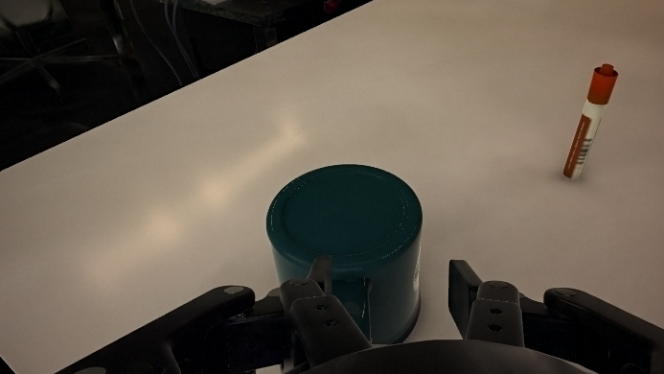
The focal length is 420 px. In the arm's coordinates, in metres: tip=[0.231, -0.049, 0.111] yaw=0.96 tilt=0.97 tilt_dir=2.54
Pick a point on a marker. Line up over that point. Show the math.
Marker: pixel (576, 169)
Where the gripper would land: below the image
Offset right in the image: about 0.196 m
Offset up in the image: about 0.221 m
Image right, in the arm's axes = (cos(yaw), sin(yaw)) = (cos(0.96), sin(0.96)) = (0.574, 0.819)
Image up, in the arm's axes = (-sin(yaw), cos(yaw)) = (-0.819, 0.574)
Move = offset right * image right + offset up * image up = 0.196 * (0.574, 0.819) + 0.221 * (-0.819, 0.574) = (-0.068, 0.287) m
Target = tip + move = (0.231, -0.049) + (-0.068, 0.287) = (0.163, 0.238) m
Distance to move = sqrt((-0.068)^2 + 0.287^2) = 0.295 m
Lined up before moving (within 0.02 m)? 0.295 >= 0.02, so no
